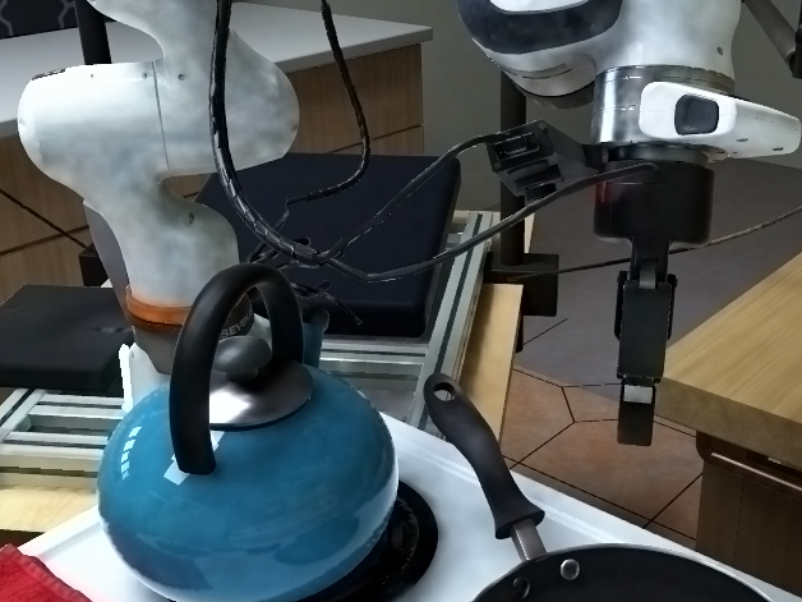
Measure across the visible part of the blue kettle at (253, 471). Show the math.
Physical size ≈ 17.5 cm
Edges: (175, 600), (318, 368)
Size in the image = √((318 - 175)² + (600 - 368)²) = 273 px
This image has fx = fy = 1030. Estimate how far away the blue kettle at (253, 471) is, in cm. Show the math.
Depth = focal length × physical size / size in the image = 1030 × 17.5 / 273 = 66.0 cm
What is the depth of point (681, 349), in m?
0.99
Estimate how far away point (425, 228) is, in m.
1.49
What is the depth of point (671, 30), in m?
0.62
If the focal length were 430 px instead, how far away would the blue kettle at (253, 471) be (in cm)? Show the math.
Depth = focal length × physical size / size in the image = 430 × 17.5 / 273 = 27.6 cm
